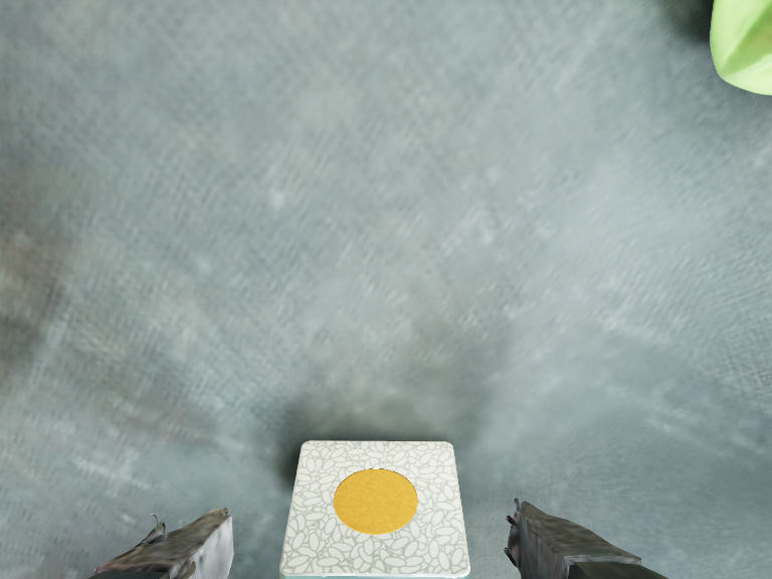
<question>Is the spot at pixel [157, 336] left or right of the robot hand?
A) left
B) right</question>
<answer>A</answer>
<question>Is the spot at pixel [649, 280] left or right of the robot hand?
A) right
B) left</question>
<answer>A</answer>
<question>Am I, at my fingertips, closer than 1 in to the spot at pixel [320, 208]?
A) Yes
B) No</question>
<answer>B</answer>
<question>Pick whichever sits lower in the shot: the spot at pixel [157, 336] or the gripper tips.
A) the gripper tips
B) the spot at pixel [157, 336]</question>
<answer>A</answer>
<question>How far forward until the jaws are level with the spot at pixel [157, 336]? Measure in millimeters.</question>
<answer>15 mm</answer>
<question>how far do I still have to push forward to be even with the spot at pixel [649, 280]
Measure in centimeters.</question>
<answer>1.2 cm</answer>
